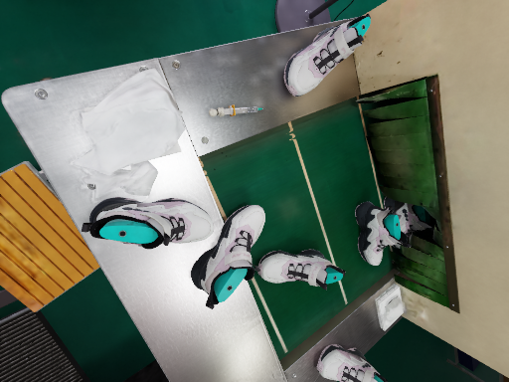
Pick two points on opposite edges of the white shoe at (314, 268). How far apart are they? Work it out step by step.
Real size ≈ 28.0 cm
Edge pixels: (259, 261), (345, 272)
Apparent size = sqrt((345 - 259)^2 + (272 - 261)^2) = 87 px
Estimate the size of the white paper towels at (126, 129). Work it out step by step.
Real size ≈ 25.2 cm
Edge pixels: (75, 164), (174, 97)
Apparent size = sqrt((174 - 75)^2 + (164 - 97)^2) = 120 px
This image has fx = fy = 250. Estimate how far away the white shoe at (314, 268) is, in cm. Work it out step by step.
Depth = focal length * real size / apparent size = 250 * 28.0 / 87 = 80.5 cm
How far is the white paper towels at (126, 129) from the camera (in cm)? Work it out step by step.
Depth = focal length * real size / apparent size = 250 * 25.2 / 120 = 52.5 cm
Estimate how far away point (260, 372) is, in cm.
80.1
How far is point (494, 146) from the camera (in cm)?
60.3
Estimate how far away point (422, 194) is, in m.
0.813
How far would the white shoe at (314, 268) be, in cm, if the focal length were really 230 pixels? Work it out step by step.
Depth = focal length * real size / apparent size = 230 * 28.0 / 87 = 74.0 cm
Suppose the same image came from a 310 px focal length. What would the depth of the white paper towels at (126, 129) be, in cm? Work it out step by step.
Depth = focal length * real size / apparent size = 310 * 25.2 / 120 = 65.1 cm
